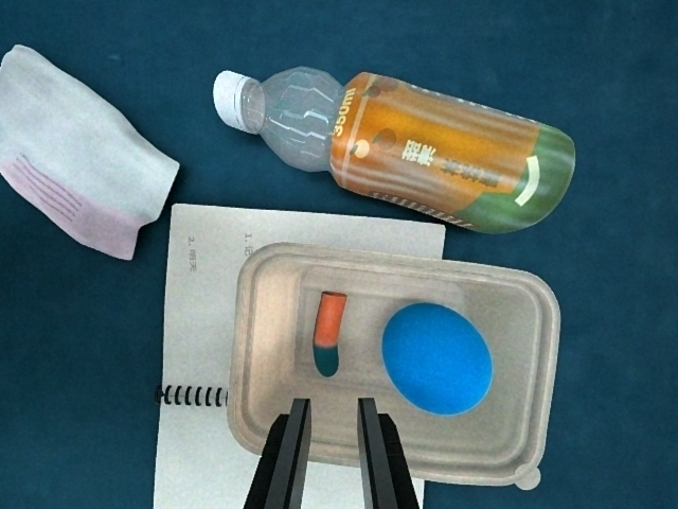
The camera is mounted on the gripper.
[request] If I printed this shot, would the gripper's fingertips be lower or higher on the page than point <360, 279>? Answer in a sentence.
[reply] The gripper's fingertips are lower in the shot.
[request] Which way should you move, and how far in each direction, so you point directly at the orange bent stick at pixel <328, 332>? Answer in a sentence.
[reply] Depth aside, aligning with the orange bent stick at pixel <328, 332> needs a move of 0.5 cm left and 0.5 cm up.
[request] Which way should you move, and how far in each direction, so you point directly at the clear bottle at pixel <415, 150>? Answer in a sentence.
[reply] Depth aside, aligning with the clear bottle at pixel <415, 150> needs a move of 4.2 cm right and 11.9 cm up.
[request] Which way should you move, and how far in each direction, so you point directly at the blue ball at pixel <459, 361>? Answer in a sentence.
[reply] Depth aside, aligning with the blue ball at pixel <459, 361> needs a move of 6.3 cm right and 1.4 cm up.
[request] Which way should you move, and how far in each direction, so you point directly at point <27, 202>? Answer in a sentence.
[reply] Depth aside, aligning with point <27, 202> needs a move of 25.3 cm left and 9.5 cm up.
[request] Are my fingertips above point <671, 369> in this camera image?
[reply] No.
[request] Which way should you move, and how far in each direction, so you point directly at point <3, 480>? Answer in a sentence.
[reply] Depth aside, aligning with point <3, 480> needs a move of 27.8 cm left and 13.2 cm down.
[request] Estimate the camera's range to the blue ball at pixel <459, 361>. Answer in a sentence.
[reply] Measured from the camera, the blue ball at pixel <459, 361> is 10.6 cm away.
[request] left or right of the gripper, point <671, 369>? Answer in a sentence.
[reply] To reach point <671, 369>, the hand has to go right.
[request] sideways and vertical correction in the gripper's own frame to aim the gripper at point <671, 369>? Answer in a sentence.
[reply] To center point <671, 369> on the tool axis, the gripper moves 27.5 cm right and 4.0 cm down.
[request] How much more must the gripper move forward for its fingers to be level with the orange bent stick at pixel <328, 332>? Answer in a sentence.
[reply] The forward offset of the orange bent stick at pixel <328, 332> from the gripper's fingertips along the tool axis is 6.2 cm.
